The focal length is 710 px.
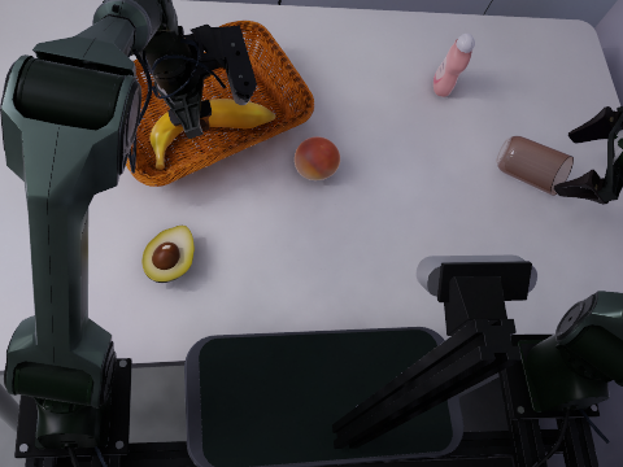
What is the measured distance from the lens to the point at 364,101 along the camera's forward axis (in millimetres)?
1143

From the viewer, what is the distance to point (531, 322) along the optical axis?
1039 mm

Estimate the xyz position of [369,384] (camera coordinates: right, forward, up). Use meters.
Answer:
(0.075, 0.919, -0.196)

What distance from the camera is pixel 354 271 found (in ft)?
3.33

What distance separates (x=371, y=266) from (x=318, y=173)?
155mm

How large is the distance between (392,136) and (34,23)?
1.909 ft

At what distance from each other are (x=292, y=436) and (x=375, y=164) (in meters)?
0.44

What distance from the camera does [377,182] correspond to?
3.560 ft

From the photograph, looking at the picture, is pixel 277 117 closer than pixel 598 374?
No

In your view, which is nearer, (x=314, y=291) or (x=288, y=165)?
(x=314, y=291)

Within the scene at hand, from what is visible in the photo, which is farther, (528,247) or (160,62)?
(528,247)

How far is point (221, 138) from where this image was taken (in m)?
1.06

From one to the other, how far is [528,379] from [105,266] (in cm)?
57.9

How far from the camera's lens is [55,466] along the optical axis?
0.81 m

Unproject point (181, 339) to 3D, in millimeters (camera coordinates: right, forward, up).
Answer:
(-171, 925, -139)

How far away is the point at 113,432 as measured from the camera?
812 mm

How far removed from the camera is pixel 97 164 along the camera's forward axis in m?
0.55
